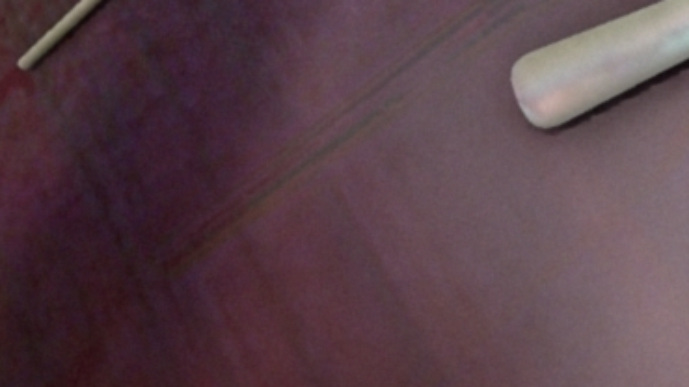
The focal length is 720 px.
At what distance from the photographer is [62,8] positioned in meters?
0.307

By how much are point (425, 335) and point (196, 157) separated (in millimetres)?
107

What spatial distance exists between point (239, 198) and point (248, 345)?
51 millimetres

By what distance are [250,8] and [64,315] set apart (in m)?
0.135

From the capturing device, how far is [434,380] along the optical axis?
0.214 metres

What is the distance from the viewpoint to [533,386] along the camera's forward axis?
201 mm

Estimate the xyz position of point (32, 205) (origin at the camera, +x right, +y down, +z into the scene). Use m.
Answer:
(-0.123, 0.005, 0.297)

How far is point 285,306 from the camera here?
0.240 metres

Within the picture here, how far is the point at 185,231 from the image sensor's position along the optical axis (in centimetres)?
26.3

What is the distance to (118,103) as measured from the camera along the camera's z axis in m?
0.286

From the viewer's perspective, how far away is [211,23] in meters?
0.272

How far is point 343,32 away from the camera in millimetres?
247

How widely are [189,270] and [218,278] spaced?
0.51 inches

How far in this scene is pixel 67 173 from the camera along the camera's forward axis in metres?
0.292

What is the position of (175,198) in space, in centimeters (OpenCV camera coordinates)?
(-6.0, 0.2, 26.7)

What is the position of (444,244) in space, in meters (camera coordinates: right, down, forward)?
(0.031, 0.016, 0.219)

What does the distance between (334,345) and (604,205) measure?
0.094 metres

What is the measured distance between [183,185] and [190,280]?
0.035 metres
